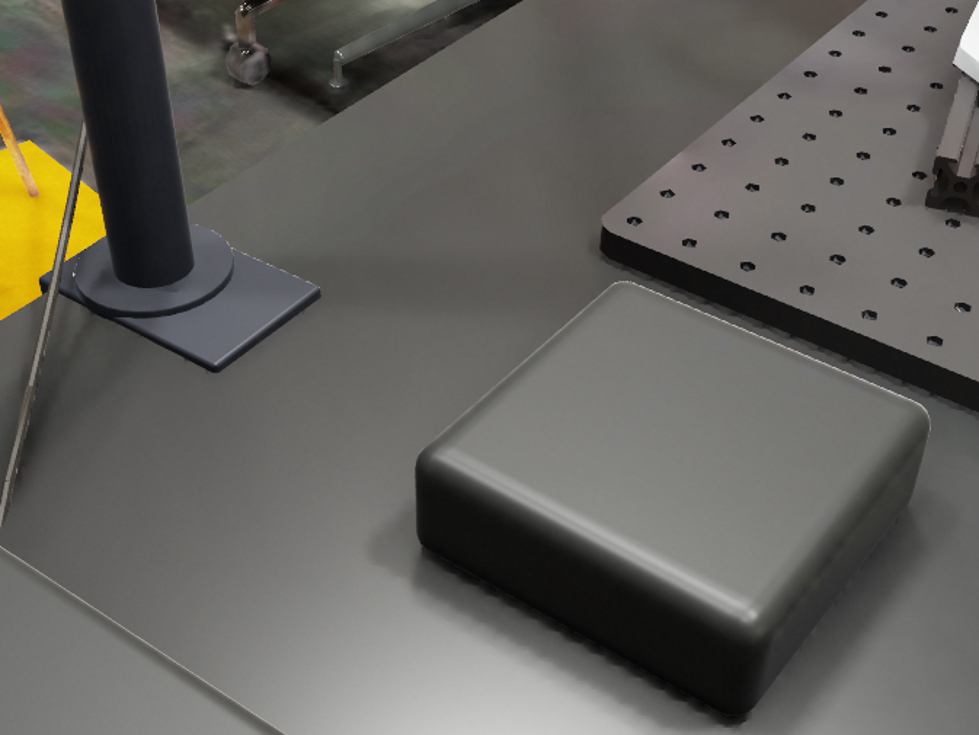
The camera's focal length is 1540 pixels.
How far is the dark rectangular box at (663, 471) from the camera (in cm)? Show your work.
Physical size ≈ 12.2 cm
Opposite edges: (500, 381), (852, 576)
Apparent size = √((852 - 500)² + (576 - 381)²) = 402 px
Depth = focal length × physical size / apparent size = 1540 × 12.2 / 402 = 46.7 cm
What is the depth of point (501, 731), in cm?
43.5
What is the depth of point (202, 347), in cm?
56.2
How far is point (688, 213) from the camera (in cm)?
61.7
